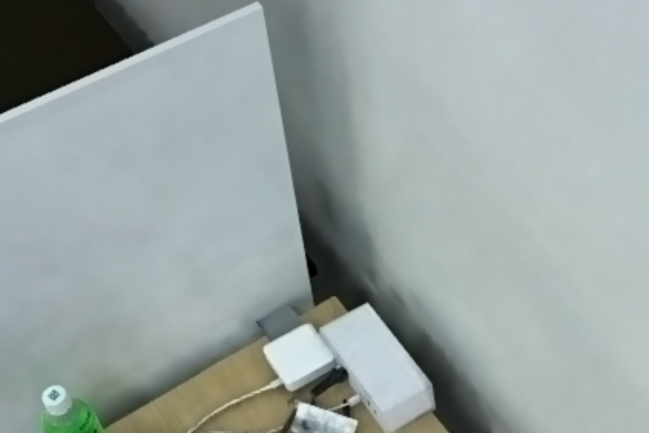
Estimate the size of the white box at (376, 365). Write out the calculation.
Actual span ≈ 19.1 cm
Edges: (340, 316), (417, 420)
Span in pixels = sqrt((417 - 340)^2 + (420 - 316)^2) = 129 px
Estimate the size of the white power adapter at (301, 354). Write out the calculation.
Actual span ≈ 8.4 cm
Edges: (274, 370), (325, 342)
Span in pixels = sqrt((325 - 274)^2 + (370 - 342)^2) = 58 px
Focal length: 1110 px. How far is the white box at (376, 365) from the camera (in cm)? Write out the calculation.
Depth = focal length * actual span / span in pixels = 1110 * 19.1 / 129 = 164.3 cm
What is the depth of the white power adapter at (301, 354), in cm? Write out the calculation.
Depth = focal length * actual span / span in pixels = 1110 * 8.4 / 58 = 160.8 cm
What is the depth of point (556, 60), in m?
1.046
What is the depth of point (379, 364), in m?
1.575
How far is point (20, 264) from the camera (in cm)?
132.3
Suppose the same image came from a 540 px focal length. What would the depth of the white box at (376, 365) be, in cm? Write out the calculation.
Depth = focal length * actual span / span in pixels = 540 * 19.1 / 129 = 80.0 cm
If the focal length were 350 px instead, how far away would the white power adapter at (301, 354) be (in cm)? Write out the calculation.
Depth = focal length * actual span / span in pixels = 350 * 8.4 / 58 = 50.7 cm
